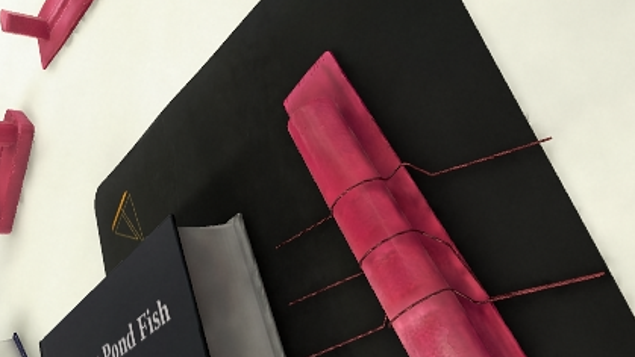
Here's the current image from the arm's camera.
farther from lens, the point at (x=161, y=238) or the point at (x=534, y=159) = point at (x=161, y=238)
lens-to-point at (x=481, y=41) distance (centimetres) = 22
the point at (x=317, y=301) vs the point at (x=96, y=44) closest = point at (x=317, y=301)
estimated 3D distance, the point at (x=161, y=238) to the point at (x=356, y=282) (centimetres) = 11
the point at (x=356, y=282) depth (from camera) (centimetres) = 26
